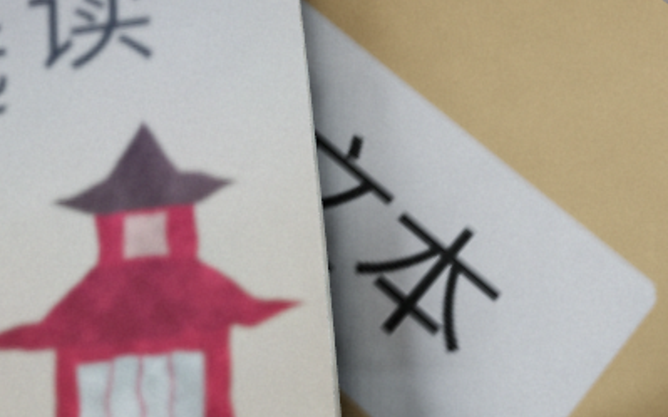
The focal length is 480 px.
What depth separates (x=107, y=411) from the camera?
0.086 metres

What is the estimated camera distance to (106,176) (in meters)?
0.094

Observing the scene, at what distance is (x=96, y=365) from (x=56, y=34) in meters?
0.060

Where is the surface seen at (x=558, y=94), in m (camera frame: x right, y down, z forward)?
(0.045, -0.023, 0.088)

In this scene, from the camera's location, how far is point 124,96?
3.77 inches

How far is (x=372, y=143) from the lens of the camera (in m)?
0.094

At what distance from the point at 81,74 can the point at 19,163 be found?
19 mm

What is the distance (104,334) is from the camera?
0.292ft

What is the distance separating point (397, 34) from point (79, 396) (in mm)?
86

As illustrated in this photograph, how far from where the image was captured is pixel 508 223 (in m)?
0.086

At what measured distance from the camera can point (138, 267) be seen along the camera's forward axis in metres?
0.090

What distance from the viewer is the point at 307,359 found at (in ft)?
0.261

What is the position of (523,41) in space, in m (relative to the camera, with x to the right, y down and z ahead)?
(0.039, -0.034, 0.091)

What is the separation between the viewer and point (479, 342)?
3.30 inches

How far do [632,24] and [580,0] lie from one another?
1.2 centimetres

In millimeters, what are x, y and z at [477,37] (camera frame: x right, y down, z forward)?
(30, -35, 93)

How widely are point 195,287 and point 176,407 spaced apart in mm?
19

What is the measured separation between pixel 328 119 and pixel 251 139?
0.055 ft
